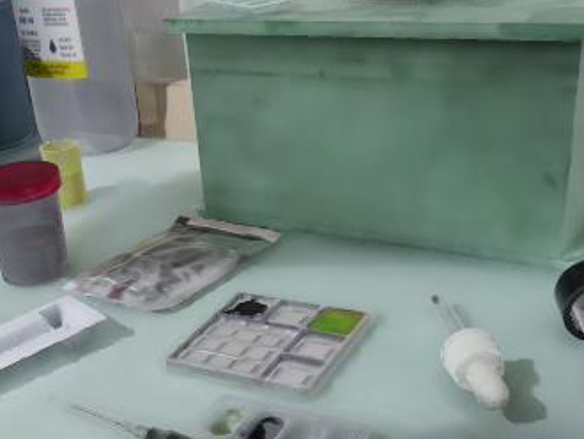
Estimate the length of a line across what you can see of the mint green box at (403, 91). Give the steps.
Actual size ≈ 12.7 cm
Edges: (393, 245), (409, 0)
Size in the image = sqrt((409 - 393)^2 + (245 - 0)^2) = 246 px
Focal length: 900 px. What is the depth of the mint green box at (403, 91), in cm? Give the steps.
Depth = focal length * actual size / size in the image = 900 * 12.7 / 246 = 46.5 cm
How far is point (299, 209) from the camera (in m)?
0.522
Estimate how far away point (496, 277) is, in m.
0.455
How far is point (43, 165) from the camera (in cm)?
50.5
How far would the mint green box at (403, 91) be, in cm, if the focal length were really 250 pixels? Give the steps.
Depth = focal length * actual size / size in the image = 250 * 12.7 / 246 = 12.9 cm
